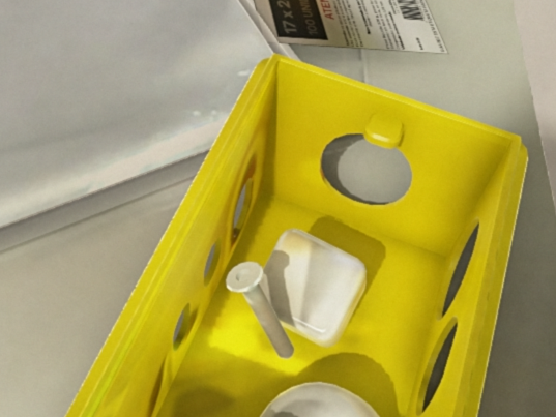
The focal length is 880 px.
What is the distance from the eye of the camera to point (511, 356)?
0.657 ft

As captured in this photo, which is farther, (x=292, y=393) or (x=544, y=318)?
(x=544, y=318)

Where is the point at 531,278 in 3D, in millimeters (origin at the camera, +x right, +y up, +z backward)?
(63, -18, -215)

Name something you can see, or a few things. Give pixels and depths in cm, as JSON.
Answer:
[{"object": "label card", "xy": [352, 2], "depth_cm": 26.8}]

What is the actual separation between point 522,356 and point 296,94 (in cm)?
8.0

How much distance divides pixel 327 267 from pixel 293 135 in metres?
0.040

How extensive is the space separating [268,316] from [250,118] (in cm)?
4.3

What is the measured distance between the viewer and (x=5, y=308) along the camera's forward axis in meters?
0.194

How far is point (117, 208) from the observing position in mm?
214

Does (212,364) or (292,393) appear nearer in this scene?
(292,393)

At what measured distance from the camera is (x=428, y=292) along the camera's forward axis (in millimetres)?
206

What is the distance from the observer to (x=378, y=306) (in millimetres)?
202

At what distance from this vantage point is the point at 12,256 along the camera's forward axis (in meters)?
0.202

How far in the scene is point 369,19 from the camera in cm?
26.4

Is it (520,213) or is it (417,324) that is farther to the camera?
(520,213)

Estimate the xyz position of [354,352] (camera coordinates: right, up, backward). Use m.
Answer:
(0.017, -0.032, -0.193)

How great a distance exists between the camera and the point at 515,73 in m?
0.263

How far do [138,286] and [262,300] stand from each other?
23mm
